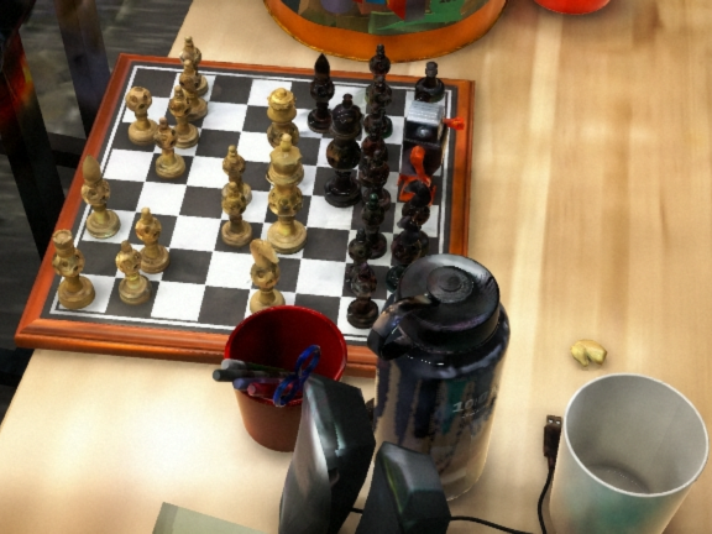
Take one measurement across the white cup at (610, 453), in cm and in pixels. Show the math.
Real size ≈ 10.2 cm
Endpoints: (557, 453), (709, 453)
Size in pixels = 709 - 557 = 152 px
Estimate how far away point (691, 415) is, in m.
0.78
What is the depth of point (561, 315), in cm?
98.1
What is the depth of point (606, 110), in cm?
115.8
